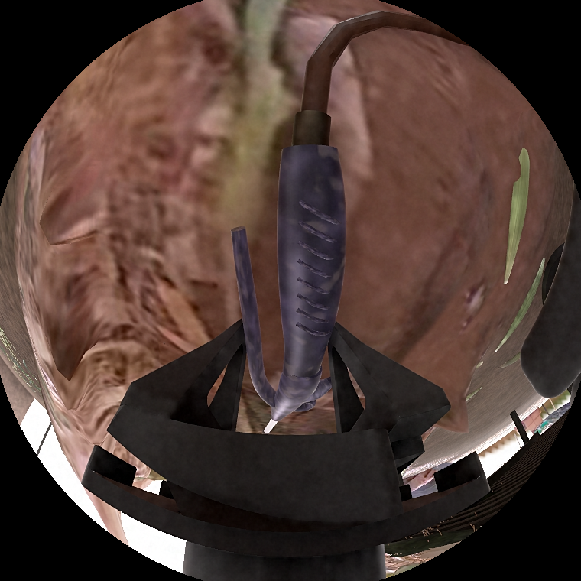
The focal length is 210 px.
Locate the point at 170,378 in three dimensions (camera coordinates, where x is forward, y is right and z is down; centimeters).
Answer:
(5.0, -3.5, 2.6)

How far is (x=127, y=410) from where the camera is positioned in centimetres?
3.6

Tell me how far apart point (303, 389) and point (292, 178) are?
109 mm

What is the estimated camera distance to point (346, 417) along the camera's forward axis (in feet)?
0.276

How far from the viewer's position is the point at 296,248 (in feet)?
0.253

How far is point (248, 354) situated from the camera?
0.107m

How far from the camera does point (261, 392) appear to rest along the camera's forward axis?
0.404ft

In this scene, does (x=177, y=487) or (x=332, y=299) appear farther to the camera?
(x=332, y=299)

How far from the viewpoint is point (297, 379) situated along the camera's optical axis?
0.111 m

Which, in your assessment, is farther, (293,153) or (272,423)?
(272,423)

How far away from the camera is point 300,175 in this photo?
66 millimetres

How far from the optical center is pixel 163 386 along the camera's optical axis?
0.151 feet

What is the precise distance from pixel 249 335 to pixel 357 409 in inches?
2.54

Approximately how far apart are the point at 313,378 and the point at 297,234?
0.265 feet

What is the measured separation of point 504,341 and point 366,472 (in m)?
0.257

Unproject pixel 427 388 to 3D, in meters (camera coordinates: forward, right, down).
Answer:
(0.046, 0.039, 0.028)

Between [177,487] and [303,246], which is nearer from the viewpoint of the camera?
[177,487]

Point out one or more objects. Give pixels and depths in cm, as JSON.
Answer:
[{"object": "narrow green strip", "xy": [526, 303], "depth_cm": 11.6}, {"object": "air blow gun", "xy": [306, 248], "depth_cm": 7.6}]
